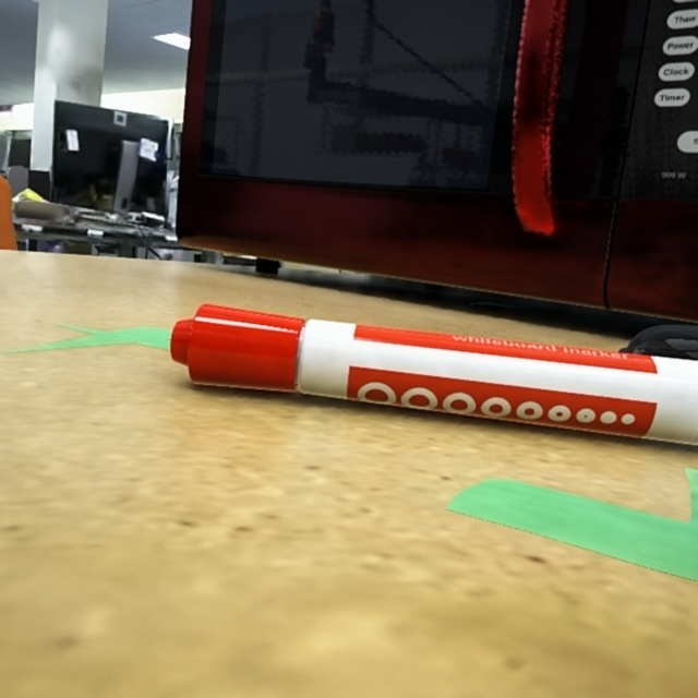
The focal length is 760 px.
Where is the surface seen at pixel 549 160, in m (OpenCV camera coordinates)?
(0.104, -0.098, 0.396)

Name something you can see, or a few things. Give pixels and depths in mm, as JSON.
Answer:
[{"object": "red white marker", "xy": [606, 401], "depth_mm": 157}]

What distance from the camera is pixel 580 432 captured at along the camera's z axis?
16.7 centimetres

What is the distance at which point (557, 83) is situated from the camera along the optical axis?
1.266 feet

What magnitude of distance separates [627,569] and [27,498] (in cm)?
7.4

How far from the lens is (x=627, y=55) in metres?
0.397

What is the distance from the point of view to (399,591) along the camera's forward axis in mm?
80

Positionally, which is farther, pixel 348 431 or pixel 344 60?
pixel 344 60

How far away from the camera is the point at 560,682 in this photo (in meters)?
0.066

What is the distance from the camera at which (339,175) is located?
1.732 ft

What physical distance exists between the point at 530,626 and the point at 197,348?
0.340 ft

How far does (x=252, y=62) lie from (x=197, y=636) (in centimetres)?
57.3

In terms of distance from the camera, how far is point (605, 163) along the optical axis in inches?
15.99

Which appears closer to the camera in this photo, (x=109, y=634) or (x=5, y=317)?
(x=109, y=634)

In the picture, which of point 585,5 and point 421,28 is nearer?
point 585,5

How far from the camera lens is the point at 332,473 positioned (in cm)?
11.7

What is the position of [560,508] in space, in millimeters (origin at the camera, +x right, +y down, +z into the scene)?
(31, 24, 113)

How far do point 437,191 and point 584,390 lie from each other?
1.098 feet
